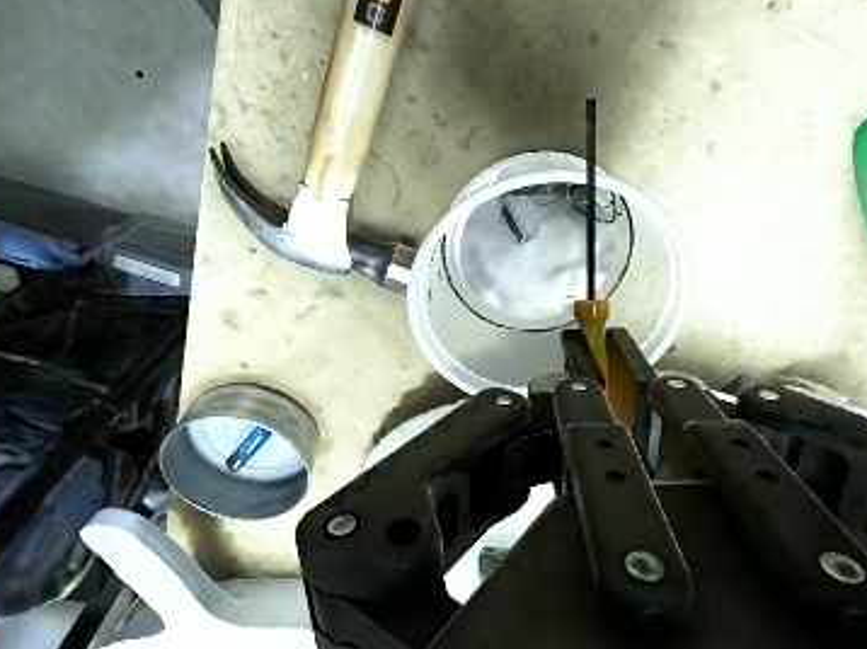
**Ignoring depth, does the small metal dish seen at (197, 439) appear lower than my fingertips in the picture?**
Yes.

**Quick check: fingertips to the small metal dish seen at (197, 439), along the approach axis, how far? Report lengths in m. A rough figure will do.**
0.12 m.

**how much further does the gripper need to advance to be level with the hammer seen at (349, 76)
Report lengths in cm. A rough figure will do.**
8 cm.

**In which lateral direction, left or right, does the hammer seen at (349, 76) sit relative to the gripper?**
Left.

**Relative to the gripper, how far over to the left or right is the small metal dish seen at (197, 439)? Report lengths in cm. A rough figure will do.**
Left: 22 cm.

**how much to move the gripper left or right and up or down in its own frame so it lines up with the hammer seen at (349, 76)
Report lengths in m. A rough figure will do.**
Left: 0.09 m / up: 0.09 m.

